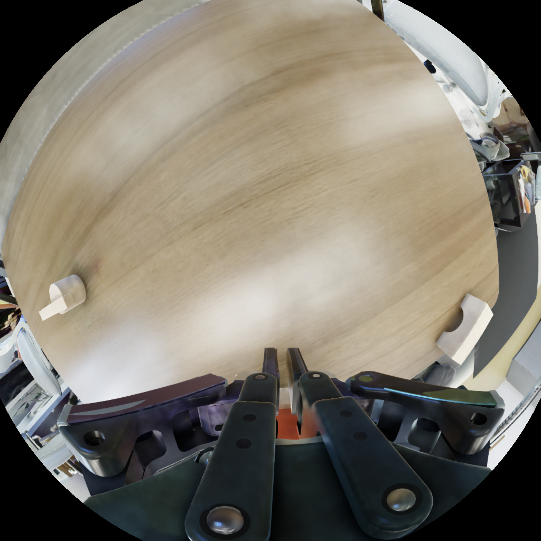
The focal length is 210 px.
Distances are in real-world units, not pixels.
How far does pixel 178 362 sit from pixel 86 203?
162 mm

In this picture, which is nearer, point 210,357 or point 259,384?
point 259,384

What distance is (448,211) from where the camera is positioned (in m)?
0.120

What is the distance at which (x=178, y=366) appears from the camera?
0.512ft

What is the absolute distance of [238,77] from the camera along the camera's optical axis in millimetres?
99

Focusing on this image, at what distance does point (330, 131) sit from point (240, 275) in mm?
114

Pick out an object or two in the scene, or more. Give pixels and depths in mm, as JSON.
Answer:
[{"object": "natural arch block", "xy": [473, 330], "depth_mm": 116}]

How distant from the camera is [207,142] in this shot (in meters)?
0.112

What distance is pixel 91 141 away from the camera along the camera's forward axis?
105mm

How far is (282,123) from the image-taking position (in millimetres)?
109

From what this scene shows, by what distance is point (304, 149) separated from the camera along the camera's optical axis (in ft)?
0.373

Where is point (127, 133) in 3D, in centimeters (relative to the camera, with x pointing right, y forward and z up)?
(-11.0, 10.7, 10.5)

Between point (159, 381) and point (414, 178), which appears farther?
point (159, 381)

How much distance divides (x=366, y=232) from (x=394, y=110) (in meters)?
0.103

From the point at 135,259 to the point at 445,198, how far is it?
0.249 m

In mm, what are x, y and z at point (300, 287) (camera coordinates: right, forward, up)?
(20, 136, -11)

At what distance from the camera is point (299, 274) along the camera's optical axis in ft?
0.440
